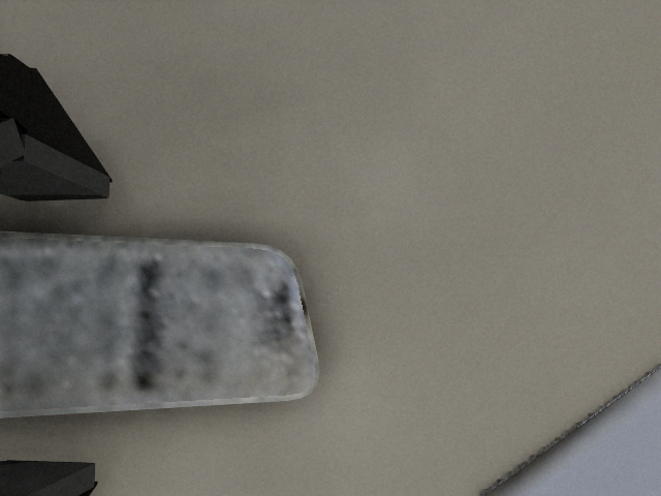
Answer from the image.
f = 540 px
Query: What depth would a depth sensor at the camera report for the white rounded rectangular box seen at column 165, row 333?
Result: 6.1 inches
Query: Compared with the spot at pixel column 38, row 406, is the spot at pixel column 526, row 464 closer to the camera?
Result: no
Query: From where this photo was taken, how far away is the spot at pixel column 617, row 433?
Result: 8.5 inches
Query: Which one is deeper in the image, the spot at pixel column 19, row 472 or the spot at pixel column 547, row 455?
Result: the spot at pixel column 547, row 455
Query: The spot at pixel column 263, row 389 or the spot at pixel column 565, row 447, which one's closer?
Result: the spot at pixel column 263, row 389
